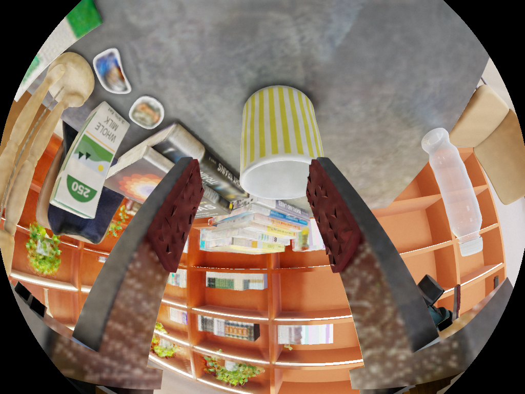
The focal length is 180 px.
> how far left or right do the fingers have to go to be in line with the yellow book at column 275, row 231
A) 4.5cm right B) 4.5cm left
A
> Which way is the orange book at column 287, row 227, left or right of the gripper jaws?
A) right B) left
A
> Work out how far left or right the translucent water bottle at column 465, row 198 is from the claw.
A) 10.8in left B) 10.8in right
B
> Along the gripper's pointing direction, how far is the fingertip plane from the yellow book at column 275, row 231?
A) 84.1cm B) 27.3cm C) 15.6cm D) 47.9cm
B
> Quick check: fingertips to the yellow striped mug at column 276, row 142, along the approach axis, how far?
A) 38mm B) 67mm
B
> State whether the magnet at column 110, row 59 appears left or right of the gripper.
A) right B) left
B
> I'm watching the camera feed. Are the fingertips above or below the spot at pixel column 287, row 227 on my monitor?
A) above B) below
A
